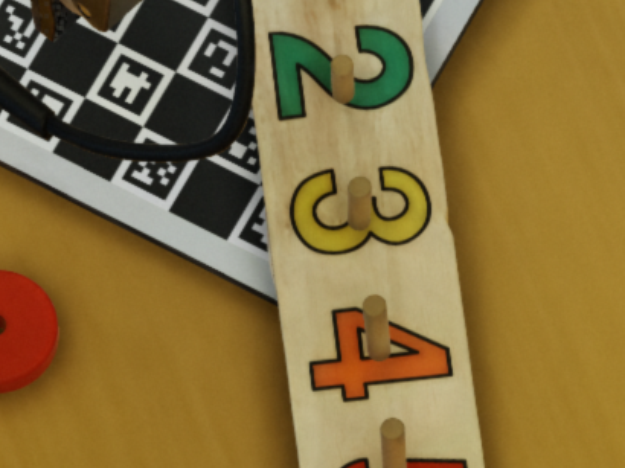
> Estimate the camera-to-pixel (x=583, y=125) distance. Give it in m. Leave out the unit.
1.90
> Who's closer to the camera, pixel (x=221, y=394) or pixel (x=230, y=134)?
pixel (x=230, y=134)
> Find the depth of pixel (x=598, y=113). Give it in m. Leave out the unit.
1.90
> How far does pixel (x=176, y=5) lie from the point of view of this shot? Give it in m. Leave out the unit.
1.91
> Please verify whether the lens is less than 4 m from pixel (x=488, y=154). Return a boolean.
true
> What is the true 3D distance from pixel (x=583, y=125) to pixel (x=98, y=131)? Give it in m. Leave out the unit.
0.15
